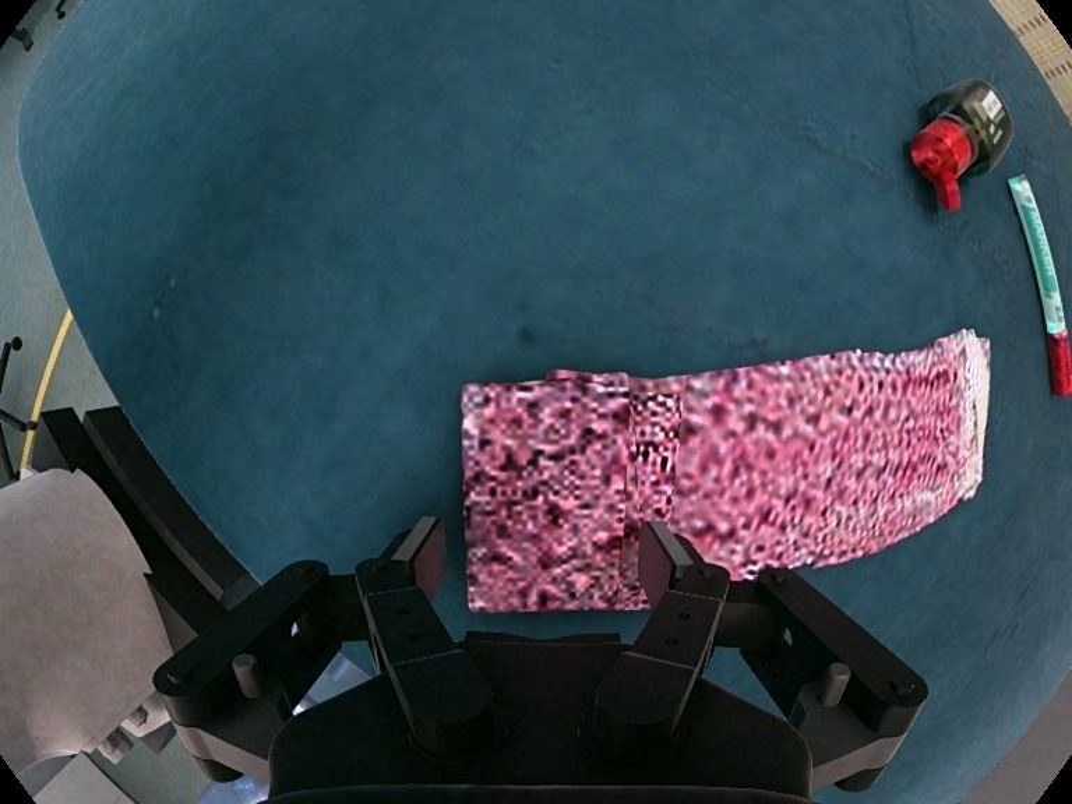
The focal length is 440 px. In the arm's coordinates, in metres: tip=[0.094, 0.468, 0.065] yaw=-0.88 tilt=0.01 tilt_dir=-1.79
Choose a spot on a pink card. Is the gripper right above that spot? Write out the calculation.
Pink card: pixel (634, 588)
Where the gripper would land: (542, 538)
Error right in the picture ≈ 0.036 m
Error up in the picture ≈ -0.022 m
Picture right, in the arm's axes = (cos(yaw), sin(yaw)) = (cos(-0.88), sin(-0.88)) = (0.637, -0.771)
Picture up, in the arm's axes = (-sin(yaw), cos(yaw)) = (0.771, 0.637)
Move = error right × picture right + error up × picture up = 0.036 × (0.637, -0.771) + (-0.022) × (0.771, 0.637) = (0.006, -0.042) m
New position = tip + move = (0.094, 0.468) + (0.006, -0.042) = (0.100, 0.426) m
Distance to move = √(0.006² + (-0.042)²) = 0.042 m
Lined up (within 0.02 m)? 0.042 ≥ 0.02, so no
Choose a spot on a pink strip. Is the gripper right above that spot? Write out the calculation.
Pink strip: pixel (751, 445)
Where the gripper would land: (542, 538)
Error right in the picture ≈ 0.081 m
Error up in the picture ≈ 0.033 m
Picture right, in the arm's axes = (cos(yaw), sin(yaw)) = (cos(-0.88), sin(-0.88)) = (0.637, -0.771)
Picture up, in the arm's axes = (-sin(yaw), cos(yaw)) = (0.771, 0.637)
Move = error right × picture right + error up × picture up = 0.081 × (0.637, -0.771) + 0.033 × (0.771, 0.637) = (0.077, -0.041) m
New position = tip + move = (0.094, 0.468) + (0.077, -0.041) = (0.171, 0.427) m
Distance to move = √(0.077² + (-0.041)²) = 0.087 m
Lined up (within 0.02 m)? 0.087 ≥ 0.02, so no
